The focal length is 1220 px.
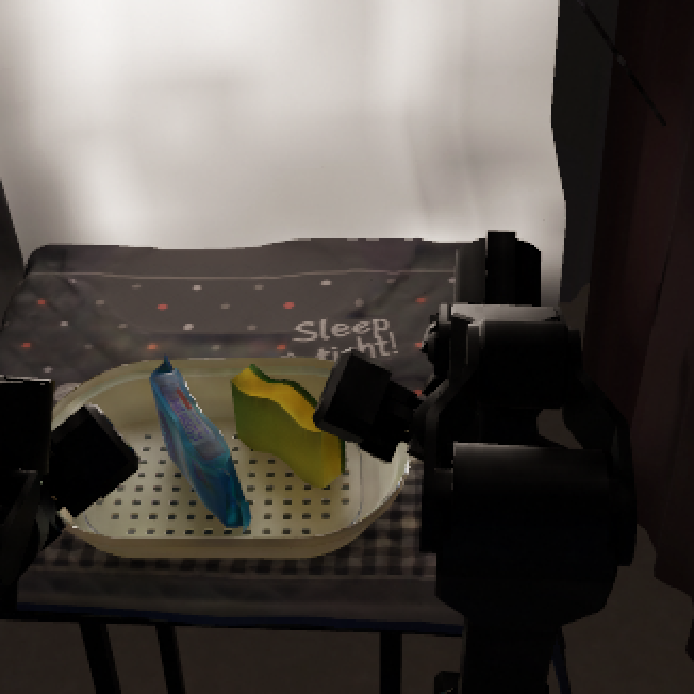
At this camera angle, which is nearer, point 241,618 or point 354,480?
point 241,618

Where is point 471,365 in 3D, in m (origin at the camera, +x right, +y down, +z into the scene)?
(0.054, 0.008, 0.541)

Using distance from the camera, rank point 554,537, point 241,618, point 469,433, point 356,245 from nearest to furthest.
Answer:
point 554,537, point 469,433, point 241,618, point 356,245

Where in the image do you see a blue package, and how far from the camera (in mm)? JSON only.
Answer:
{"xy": [220, 490], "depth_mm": 967}

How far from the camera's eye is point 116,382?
1080mm

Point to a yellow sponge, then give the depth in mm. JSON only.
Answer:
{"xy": [286, 422], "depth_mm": 1002}

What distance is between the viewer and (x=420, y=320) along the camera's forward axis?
121.1 cm

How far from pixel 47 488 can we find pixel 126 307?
1.327 feet

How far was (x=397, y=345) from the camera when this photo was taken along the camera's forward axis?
1184mm

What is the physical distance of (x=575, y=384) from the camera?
1.764ft

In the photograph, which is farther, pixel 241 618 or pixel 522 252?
pixel 241 618

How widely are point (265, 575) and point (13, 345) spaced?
396mm

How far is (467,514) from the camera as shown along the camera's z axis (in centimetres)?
47.9

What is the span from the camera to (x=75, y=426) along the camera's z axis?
0.863 m

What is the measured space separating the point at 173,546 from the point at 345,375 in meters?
0.190

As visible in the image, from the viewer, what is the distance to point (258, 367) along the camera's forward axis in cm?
109.0

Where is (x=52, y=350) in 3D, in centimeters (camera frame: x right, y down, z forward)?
(-29.1, 0.3, 118.8)

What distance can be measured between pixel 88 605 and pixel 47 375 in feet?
0.961

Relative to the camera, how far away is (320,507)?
1.006 m
